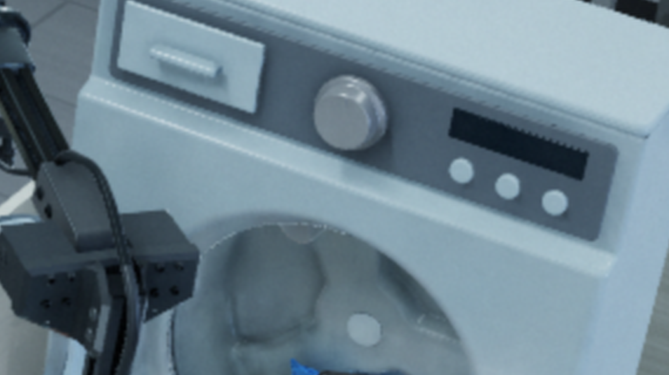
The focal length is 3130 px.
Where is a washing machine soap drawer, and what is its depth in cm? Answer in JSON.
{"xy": [186, 62], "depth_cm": 202.1}
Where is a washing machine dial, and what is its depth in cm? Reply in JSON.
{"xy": [339, 106], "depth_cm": 197.8}
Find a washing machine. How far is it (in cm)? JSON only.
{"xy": [510, 111], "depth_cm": 194.5}
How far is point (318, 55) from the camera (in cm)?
199.0
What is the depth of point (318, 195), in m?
2.02
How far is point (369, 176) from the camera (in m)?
2.01
